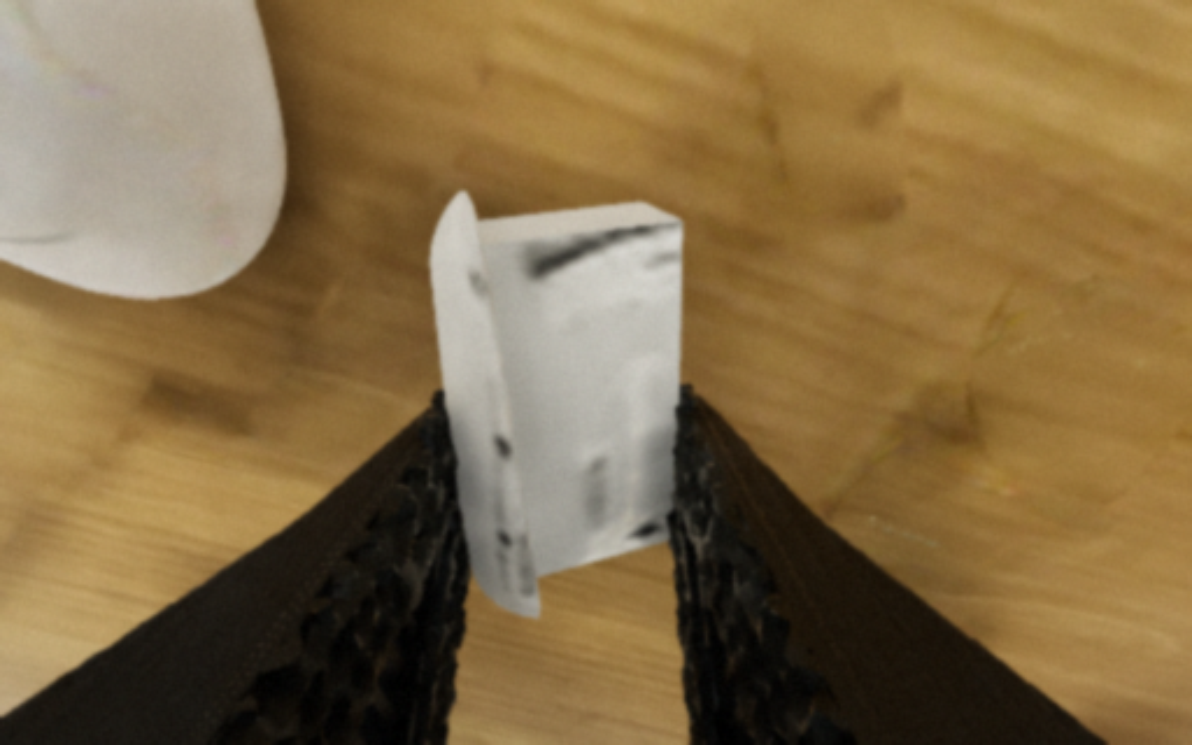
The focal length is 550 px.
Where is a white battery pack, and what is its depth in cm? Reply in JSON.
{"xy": [541, 306], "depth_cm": 6.3}
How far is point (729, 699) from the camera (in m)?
0.066
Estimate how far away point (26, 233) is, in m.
0.074
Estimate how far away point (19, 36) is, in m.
0.058
